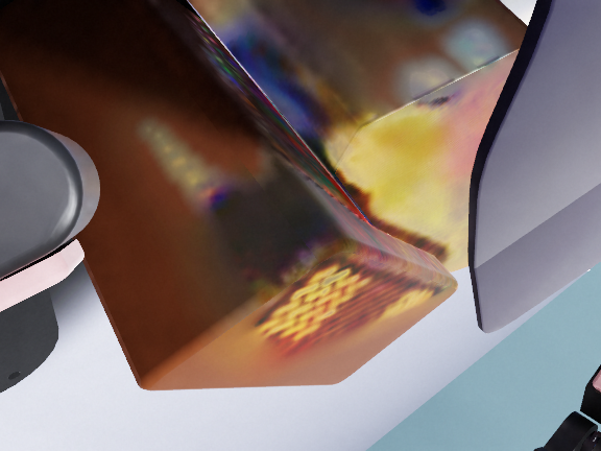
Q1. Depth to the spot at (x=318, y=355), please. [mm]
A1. About 895 millimetres.

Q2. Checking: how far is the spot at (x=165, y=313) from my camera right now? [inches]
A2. Approximately 26.6 inches.

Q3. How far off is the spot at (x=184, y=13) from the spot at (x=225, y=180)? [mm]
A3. ~399 millimetres

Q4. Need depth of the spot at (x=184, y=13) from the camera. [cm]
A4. Maybe 102.5 centimetres.

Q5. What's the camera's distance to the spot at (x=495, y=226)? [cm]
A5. Estimated at 7.8 centimetres.

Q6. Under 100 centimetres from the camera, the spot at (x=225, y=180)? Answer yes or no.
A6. Yes

